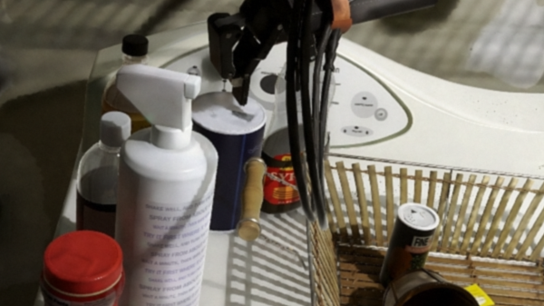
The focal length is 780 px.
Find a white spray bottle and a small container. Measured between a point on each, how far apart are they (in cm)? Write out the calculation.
White spray bottle: at (178, 204), depth ≈ 63.6 cm
Small container: at (415, 233), depth ≈ 76.8 cm
Gap in the image plane ≈ 23.2 cm
Depth gap = 76.8 − 63.6 = 13.2 cm
Total distance = √(gap in the image plane² + depth gap²) = √(23.2² + 13.2²) = 26.7 cm
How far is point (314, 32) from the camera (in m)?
0.582
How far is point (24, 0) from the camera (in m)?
1.246
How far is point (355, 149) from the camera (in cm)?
100.0
